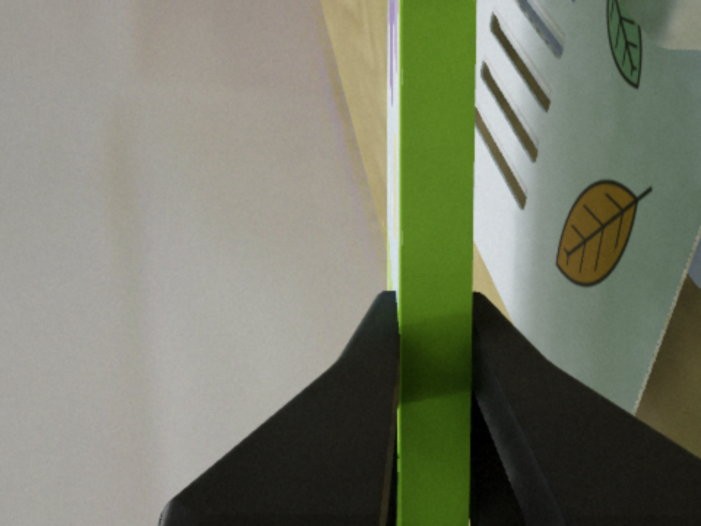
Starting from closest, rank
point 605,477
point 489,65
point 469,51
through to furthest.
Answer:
1. point 605,477
2. point 469,51
3. point 489,65

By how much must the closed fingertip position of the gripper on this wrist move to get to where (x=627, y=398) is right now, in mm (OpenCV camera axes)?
(50, 21, 72)

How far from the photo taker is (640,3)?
0.185 meters

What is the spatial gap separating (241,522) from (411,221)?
0.058 m

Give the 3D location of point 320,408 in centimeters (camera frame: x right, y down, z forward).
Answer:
(-0.3, 1.6, 11.7)

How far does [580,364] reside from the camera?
26.5 centimetres

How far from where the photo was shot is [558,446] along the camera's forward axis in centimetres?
10.7

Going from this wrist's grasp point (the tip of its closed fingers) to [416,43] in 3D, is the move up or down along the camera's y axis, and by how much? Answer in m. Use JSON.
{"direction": "up", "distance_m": 0.037}

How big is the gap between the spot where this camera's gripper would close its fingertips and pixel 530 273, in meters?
0.131

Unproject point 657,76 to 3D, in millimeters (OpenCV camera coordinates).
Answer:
(64, -39, 223)

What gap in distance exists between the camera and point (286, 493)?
0.097m

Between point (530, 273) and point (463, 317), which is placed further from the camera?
point (530, 273)

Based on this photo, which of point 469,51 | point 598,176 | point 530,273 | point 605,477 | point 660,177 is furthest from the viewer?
point 530,273

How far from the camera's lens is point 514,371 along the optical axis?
0.421 ft

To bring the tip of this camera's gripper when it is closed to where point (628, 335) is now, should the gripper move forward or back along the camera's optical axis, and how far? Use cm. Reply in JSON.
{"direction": "forward", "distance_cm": 7.0}

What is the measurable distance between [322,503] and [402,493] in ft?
0.177

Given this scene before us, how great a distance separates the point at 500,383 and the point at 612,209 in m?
0.130

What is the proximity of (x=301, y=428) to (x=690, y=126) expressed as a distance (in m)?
0.131

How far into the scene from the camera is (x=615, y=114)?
0.243 meters

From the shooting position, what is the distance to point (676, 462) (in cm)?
10.3

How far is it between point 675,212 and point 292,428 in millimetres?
131

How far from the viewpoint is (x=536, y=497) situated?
4.15 inches

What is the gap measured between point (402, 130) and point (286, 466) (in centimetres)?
5.2

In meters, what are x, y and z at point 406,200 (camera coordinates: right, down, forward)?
(0.007, -0.008, 0.140)

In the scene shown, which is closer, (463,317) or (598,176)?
(463,317)

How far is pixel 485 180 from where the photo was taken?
0.327 meters

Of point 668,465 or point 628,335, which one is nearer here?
point 668,465
